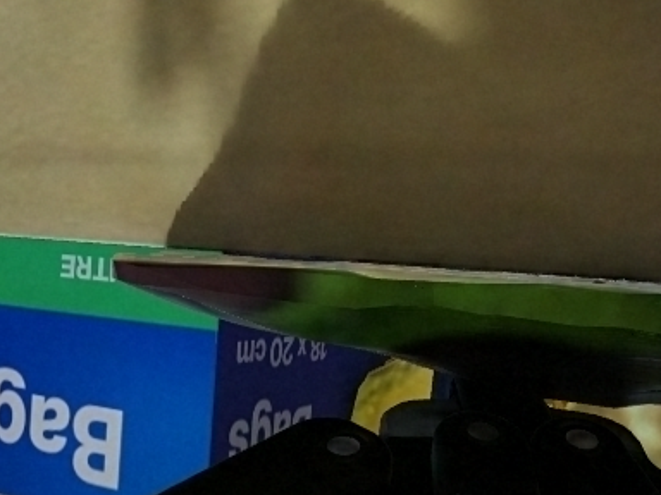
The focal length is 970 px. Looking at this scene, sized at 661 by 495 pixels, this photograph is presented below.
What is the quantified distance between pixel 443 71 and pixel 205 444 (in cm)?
14.6

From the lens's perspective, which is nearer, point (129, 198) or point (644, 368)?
point (644, 368)

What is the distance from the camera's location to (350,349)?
0.33m

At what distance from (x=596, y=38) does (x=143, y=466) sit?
0.18 meters

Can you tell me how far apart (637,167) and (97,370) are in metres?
0.19

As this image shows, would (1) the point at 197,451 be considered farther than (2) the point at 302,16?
Yes

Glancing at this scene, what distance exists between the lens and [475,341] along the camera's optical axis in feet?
0.38

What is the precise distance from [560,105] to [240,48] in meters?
0.06

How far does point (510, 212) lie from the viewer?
0.14 meters

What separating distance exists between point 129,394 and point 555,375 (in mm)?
174

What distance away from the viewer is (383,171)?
15.2 cm

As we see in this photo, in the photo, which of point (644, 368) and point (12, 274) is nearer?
point (644, 368)

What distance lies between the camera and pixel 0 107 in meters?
0.20

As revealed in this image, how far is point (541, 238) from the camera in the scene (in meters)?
0.14

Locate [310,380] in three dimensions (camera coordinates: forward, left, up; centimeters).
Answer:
(30.4, 0.6, -4.2)

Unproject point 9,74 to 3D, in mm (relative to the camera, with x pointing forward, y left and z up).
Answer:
(196, 66, 35)

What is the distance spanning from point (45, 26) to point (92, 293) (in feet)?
0.35

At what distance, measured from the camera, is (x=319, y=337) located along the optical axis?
113 millimetres

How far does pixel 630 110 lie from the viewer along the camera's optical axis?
133mm

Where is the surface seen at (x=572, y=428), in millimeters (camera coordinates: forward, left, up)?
(126, -31, -23)

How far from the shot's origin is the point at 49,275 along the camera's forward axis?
0.945 feet

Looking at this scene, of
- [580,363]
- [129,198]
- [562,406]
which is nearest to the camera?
[580,363]

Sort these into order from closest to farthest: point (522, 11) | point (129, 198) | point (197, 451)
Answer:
point (522, 11)
point (129, 198)
point (197, 451)
